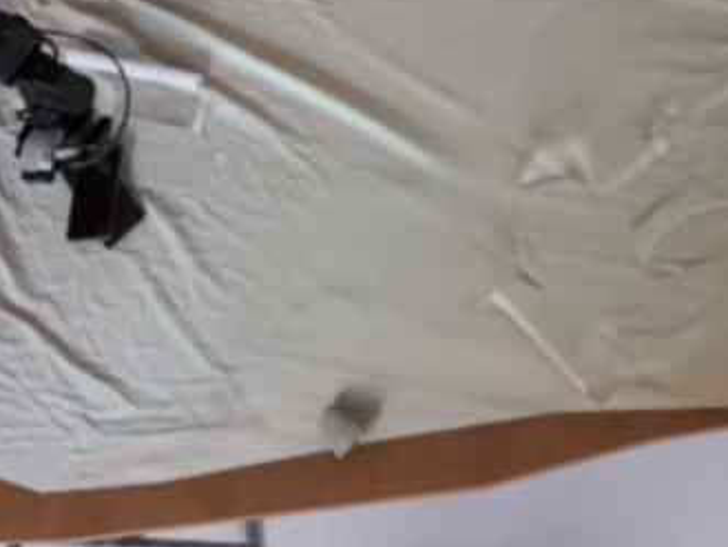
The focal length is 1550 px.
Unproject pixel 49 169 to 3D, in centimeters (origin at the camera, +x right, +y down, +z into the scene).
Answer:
(-43.8, -14.4, 214.1)

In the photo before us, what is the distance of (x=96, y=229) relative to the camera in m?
2.28

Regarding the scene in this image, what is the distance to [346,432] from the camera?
2.03 meters

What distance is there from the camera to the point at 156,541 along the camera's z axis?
8.171 feet

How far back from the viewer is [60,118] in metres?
2.17

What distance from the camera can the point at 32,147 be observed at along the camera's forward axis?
7.079 feet

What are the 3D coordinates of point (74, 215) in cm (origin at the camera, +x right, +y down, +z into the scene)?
(-43.4, -8.6, 230.1)

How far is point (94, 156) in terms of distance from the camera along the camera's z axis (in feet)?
7.22

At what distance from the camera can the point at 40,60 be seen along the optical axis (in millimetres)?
2090

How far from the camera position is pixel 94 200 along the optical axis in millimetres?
2303

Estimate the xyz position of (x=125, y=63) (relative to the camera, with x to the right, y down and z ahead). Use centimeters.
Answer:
(-37.2, -32.7, 238.9)

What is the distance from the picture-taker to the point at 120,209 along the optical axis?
2.30 m
